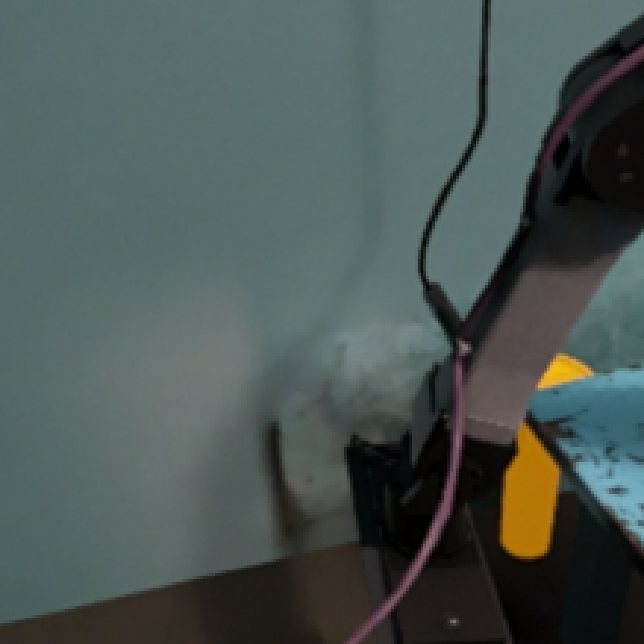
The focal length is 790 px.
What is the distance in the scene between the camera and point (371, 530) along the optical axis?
0.71 m

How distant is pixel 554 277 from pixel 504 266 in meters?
0.03

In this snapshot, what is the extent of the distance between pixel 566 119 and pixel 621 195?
0.05 m

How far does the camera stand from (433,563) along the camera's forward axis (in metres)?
0.67

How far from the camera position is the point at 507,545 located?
1123 millimetres

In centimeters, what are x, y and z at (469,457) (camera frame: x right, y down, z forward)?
(10.0, 9.6, 59.5)

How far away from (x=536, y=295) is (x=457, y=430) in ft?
0.34

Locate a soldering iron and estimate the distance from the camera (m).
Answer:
(445, 310), 0.777 m

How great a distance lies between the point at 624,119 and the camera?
0.43 m

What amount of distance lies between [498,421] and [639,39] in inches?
10.08

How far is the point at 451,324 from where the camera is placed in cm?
78.8

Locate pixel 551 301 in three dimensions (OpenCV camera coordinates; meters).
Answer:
(0.137, -0.014, 0.525)

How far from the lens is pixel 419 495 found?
0.61 m

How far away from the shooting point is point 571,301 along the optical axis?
52.5cm

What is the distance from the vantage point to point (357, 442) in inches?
30.24
